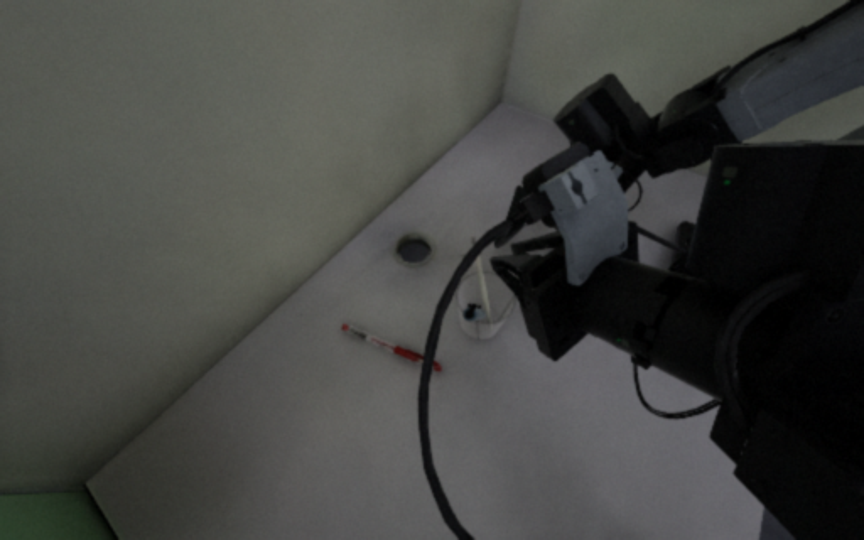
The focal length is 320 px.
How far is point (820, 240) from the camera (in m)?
0.113
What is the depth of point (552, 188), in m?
0.172
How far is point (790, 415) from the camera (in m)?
0.105
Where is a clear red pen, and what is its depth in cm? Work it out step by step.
Pixel: (375, 340)
Edges: (342, 326), (406, 354)
Size in the image = sqrt((406 - 342)^2 + (354 - 326)^2) = 70 px
True size ≈ 9.8 cm
Depth = focal length * true size / size in the image = 320 * 9.8 / 70 = 44.8 cm
